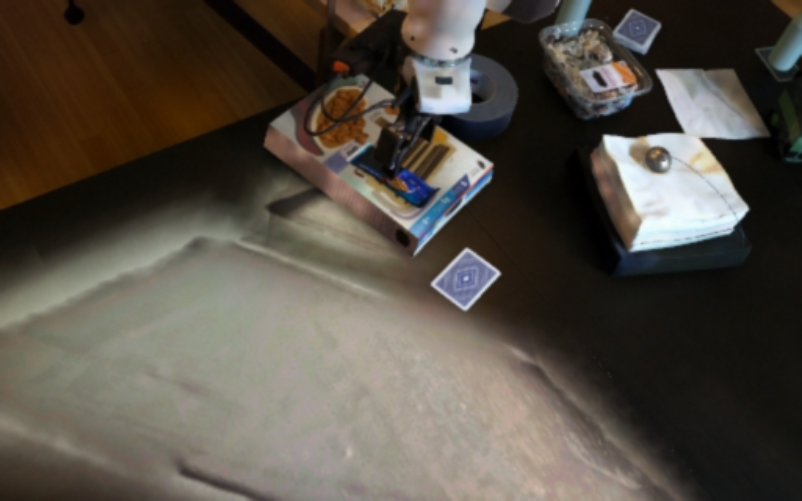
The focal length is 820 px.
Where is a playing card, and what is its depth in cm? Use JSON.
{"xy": [469, 273], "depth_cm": 116.2}
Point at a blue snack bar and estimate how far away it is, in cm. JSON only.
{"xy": [420, 193], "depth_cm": 116.1}
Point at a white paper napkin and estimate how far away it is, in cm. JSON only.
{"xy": [696, 105], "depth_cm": 143.0}
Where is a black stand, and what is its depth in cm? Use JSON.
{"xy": [578, 169], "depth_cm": 126.8}
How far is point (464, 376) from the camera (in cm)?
107.0
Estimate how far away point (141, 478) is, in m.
0.94
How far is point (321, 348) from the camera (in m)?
1.06
